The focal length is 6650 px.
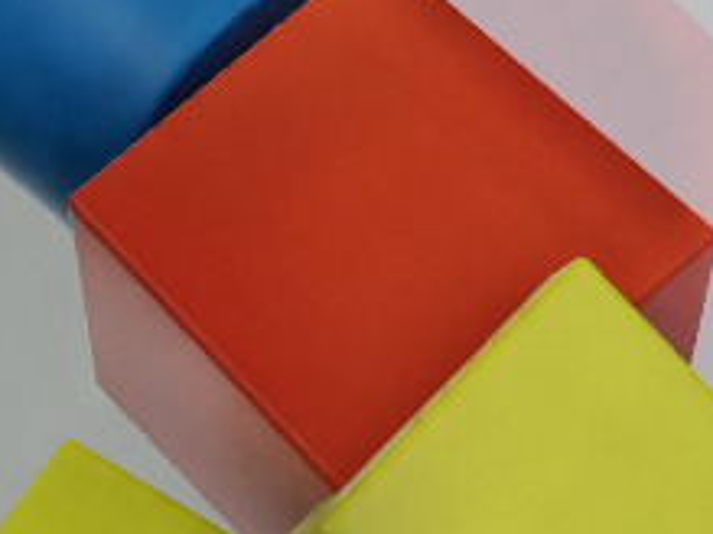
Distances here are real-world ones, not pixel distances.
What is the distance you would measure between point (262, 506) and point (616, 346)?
3.4 centimetres

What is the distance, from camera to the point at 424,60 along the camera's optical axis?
496 millimetres

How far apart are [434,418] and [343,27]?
0.037m

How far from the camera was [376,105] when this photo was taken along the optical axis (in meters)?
0.494

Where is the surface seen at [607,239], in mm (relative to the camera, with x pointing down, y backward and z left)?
(-2, -489, -18)

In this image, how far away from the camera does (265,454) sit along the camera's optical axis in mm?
490

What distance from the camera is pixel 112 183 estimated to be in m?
0.492

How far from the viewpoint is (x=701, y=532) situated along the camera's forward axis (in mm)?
480

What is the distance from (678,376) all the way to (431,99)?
3.0 centimetres

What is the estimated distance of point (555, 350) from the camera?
1.574 ft

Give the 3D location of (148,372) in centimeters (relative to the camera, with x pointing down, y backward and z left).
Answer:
(0.8, -50.3, 1.6)

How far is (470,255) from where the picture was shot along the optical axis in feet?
1.603

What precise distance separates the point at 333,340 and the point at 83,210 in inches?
0.85

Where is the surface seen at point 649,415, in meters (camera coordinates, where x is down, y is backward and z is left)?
(0.011, -0.481, -0.021)

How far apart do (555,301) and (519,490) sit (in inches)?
0.56

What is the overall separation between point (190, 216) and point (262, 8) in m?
0.021

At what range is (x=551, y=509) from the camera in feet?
1.565

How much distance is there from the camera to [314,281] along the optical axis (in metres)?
0.488
